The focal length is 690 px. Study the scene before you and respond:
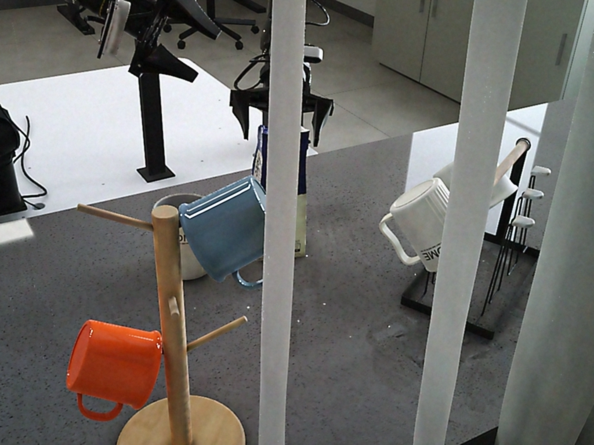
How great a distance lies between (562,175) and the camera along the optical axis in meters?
0.61

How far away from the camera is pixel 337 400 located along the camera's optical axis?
0.79 meters

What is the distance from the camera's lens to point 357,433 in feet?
2.45

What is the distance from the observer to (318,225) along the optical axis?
1098mm

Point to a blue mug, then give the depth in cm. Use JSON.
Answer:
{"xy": [234, 213], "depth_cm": 55.4}

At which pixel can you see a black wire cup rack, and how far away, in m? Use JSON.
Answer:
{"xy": [501, 234], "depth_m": 1.060}

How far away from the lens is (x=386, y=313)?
0.92 meters

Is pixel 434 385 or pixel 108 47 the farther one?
pixel 108 47

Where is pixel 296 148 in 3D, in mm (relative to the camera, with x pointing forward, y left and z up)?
(396, 0, 43)

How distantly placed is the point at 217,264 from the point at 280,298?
0.11 m

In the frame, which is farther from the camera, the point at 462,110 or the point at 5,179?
the point at 5,179

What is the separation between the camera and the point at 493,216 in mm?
1143

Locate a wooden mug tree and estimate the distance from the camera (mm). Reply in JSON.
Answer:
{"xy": [184, 419], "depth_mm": 681}

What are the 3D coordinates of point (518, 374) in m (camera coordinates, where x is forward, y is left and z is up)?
(0.705, -0.225, -0.155)

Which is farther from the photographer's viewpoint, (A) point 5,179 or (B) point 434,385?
(A) point 5,179

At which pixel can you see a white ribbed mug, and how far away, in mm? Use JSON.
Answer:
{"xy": [424, 209], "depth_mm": 856}

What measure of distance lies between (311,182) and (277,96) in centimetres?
79.8

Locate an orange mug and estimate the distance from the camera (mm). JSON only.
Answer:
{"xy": [130, 365], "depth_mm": 614}

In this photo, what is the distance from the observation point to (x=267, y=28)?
1.14 m

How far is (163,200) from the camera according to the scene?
0.96 meters

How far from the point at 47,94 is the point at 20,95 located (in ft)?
0.21

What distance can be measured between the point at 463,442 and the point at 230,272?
0.34 metres
